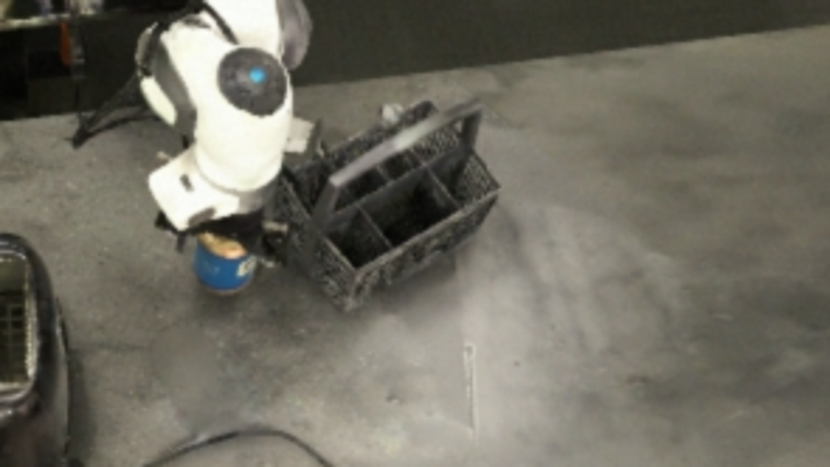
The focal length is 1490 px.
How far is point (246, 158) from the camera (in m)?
1.431
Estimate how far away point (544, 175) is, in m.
1.899
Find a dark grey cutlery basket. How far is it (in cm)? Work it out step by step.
Pixel: (434, 212)
Endpoints: (361, 132), (432, 264)
Apparent span = √((432 - 361)² + (264 - 132)²) = 150 px
Real span ≈ 18.2 cm
Distance = focal length × real span / apparent span = 1490 × 18.2 / 150 = 180.8 cm
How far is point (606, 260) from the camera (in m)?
1.856
